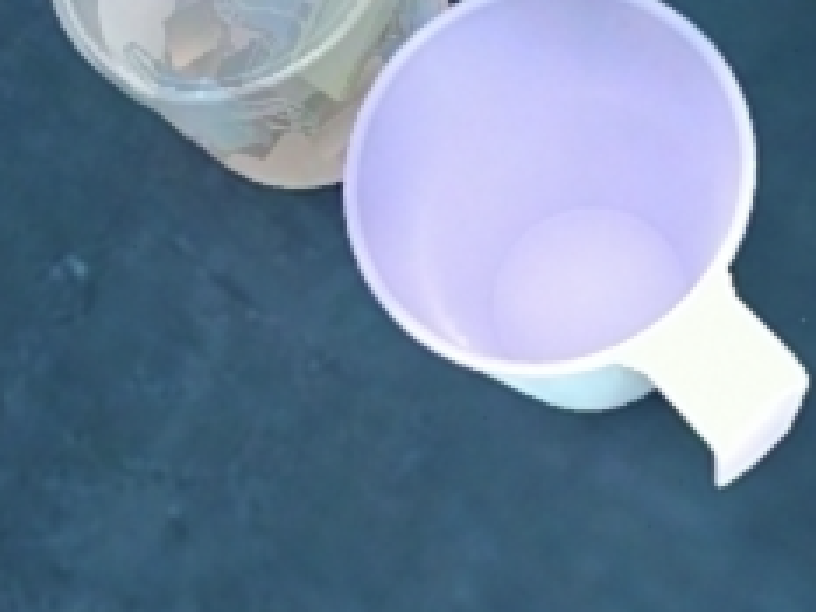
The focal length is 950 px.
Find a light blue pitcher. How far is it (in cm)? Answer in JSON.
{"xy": [485, 194], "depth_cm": 25.3}
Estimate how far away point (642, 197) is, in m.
0.266
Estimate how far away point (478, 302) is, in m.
0.271
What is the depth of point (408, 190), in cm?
21.6
